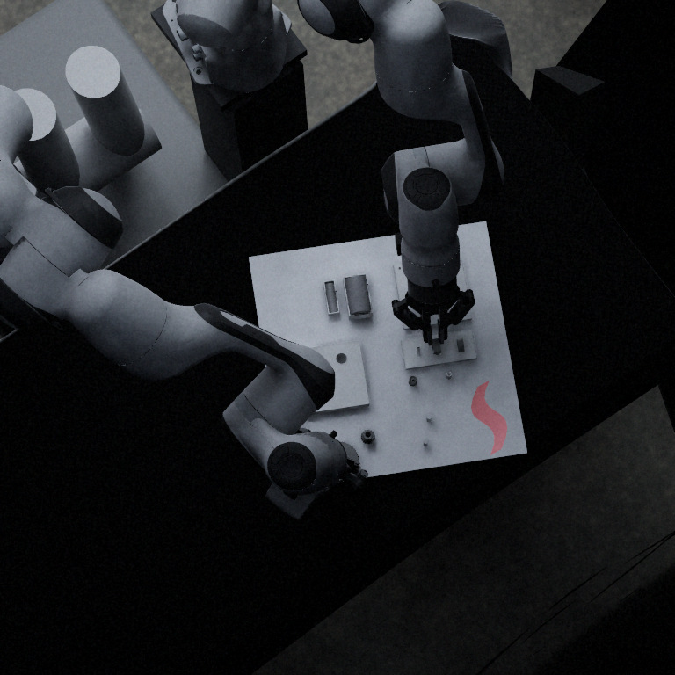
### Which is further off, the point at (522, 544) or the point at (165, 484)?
The point at (522, 544).

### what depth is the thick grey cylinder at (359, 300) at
Approx. 3.74 m.

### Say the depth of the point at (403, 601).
Approx. 4.40 m.

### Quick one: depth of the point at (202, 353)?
Approx. 3.28 m.

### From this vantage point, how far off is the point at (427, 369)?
Approx. 3.74 m.

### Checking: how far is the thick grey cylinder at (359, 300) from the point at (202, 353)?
Approx. 0.51 m.

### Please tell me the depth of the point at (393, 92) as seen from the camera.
Approx. 3.35 m.

